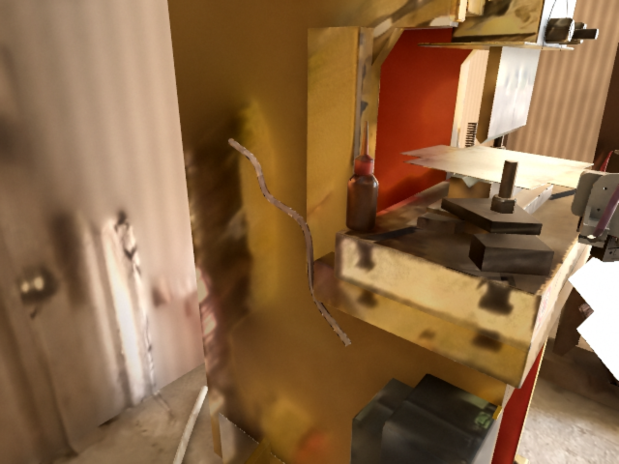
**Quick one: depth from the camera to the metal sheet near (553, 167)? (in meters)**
about 0.604 m

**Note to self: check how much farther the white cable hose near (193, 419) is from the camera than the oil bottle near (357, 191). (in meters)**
about 0.835 m

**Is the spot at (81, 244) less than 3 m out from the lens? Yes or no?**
yes

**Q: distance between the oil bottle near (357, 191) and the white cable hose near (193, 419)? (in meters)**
about 1.149 m

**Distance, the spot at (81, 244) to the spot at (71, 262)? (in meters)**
about 0.057 m

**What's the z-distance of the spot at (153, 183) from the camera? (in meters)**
about 1.302 m

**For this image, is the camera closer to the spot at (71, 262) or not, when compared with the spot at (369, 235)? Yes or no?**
no

